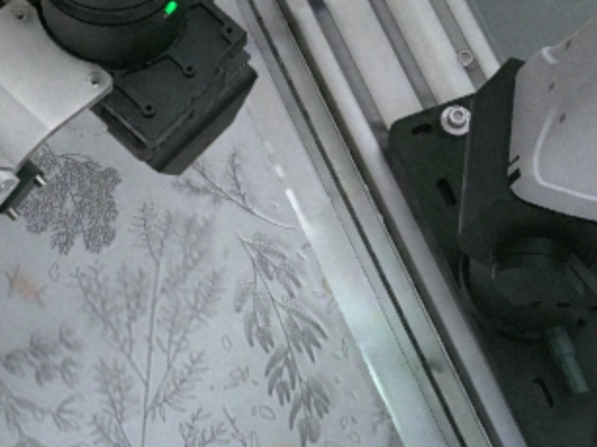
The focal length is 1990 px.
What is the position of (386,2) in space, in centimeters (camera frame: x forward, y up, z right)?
(103.3, 11.5, 4.6)

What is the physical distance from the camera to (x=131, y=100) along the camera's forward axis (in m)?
0.77

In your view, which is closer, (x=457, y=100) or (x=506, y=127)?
(x=506, y=127)

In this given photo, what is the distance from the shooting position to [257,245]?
3.179 ft

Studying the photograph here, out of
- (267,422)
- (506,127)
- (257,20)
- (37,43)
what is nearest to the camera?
(37,43)

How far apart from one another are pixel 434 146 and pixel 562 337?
0.387 ft

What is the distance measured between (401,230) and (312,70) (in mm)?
110

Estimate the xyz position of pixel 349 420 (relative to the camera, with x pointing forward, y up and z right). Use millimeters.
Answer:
(937, -93, 24)

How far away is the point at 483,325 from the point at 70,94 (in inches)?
10.76

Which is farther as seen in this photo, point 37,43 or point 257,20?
point 257,20

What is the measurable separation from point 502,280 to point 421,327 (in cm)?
14.7

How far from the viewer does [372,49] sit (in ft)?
3.35

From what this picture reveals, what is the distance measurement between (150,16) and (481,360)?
30.2cm

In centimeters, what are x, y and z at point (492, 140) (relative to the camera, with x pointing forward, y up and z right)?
(82.5, 3.4, 8.1)

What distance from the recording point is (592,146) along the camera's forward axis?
77.1 centimetres

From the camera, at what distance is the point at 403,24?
3.373ft

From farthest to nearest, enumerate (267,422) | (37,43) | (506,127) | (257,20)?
(257,20) → (267,422) → (506,127) → (37,43)

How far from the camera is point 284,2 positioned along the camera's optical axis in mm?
1029

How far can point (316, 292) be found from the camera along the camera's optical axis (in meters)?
0.96

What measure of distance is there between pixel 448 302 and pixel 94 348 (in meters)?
0.17

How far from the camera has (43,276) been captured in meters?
0.95

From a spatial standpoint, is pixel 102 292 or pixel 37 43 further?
pixel 102 292

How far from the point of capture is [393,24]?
1030mm
